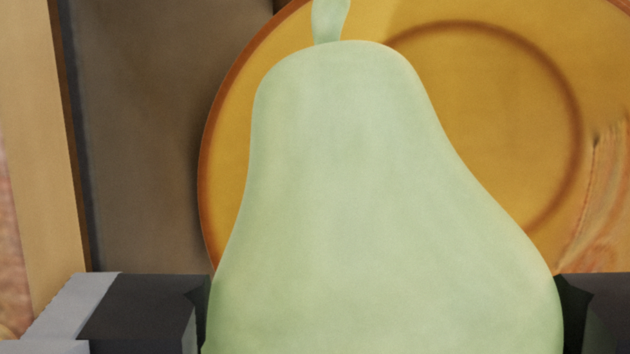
- Compute the depth of the surface at (107, 87) in camera coordinates. Measure in cm. Digits only.
= 8.8
- Distance of the surface at (206, 261) from camera < 7 centimeters?
= no
- How much distance lies between the surface at (594, 159) and the surface at (206, 261), point to point, in cm? Digits only.
= 8.1
- Am I right that the surface at (226, 258) is closer to the camera than the surface at (594, 159), or not?
= yes
- how far apart the surface at (71, 305) and the surface at (70, 309)
Measure in cm. Digits only.
= 0.1
- The surface at (56, 165) is how far from the camera, in cm? Digits only.
= 8.1
- How far are the surface at (107, 87) and the surface at (226, 258) from each other, in cm? Digits only.
= 3.1
